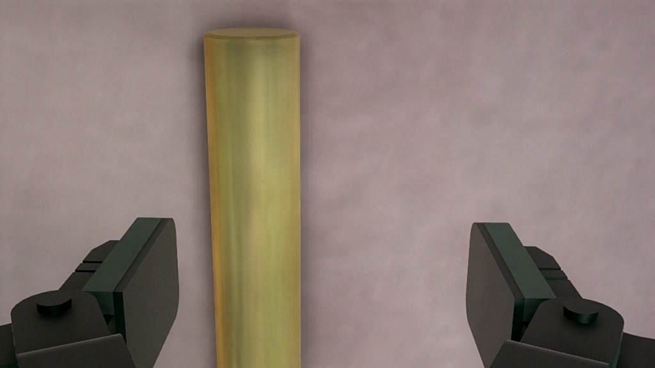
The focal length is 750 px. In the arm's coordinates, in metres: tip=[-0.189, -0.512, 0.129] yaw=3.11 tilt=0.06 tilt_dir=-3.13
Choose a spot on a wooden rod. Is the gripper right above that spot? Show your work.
Wooden rod: pixel (256, 207)
Where the gripper would land: (313, 164)
Gap right in the picture ≈ -0.016 m
Gap up in the picture ≈ -0.005 m
Picture right, in the arm's axes = (cos(yaw), sin(yaw)) = (cos(3.11), sin(3.11)) = (-1.000, 0.032)
Picture up, in the arm's axes = (-sin(yaw), cos(yaw)) = (-0.032, -1.000)
Move = gap right * picture right + gap up * picture up = -0.016 * (-1.000, 0.032) + (-0.005) * (-0.032, -1.000) = (0.016, 0.004) m
Target = tip + move = (-0.189, -0.512) + (0.016, 0.004) = (-0.173, -0.508) m
Length of the move = sqrt(0.016^2 + 0.004^2) = 0.016 m
Lined up (within 0.02 m)? 0.016 < 0.02, so yes
